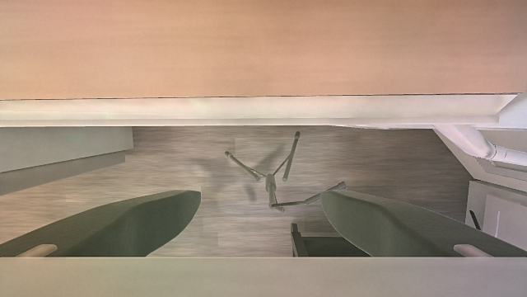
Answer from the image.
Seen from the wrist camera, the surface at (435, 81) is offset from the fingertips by 12.6 centimetres to the right.
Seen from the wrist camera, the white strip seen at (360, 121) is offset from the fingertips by 7.9 centimetres to the right.
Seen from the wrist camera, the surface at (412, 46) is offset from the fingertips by 10.8 centimetres to the right.
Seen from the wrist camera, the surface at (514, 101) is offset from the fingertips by 19.6 centimetres to the right.
